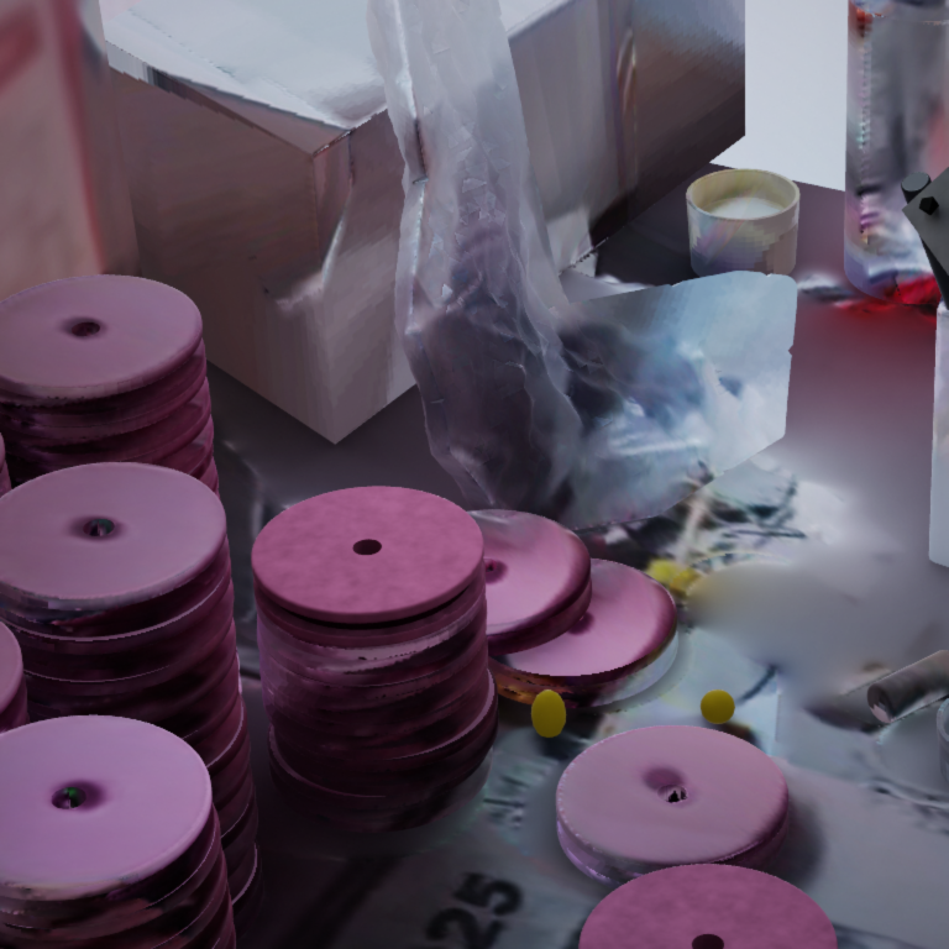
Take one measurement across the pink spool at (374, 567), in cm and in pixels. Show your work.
Real span ~ 8.7 cm
Opposite edges: (252, 567), (485, 567)
Span in the image = 485 - 252 = 233 px
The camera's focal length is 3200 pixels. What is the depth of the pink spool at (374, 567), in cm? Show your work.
Depth = focal length * real span / span in the image = 3200 * 8.7 / 233 = 119.5 cm
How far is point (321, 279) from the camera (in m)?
1.420
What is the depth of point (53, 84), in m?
1.460
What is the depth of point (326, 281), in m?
1.423
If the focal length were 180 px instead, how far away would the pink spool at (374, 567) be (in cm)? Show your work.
Depth = focal length * real span / span in the image = 180 * 8.7 / 233 = 6.7 cm
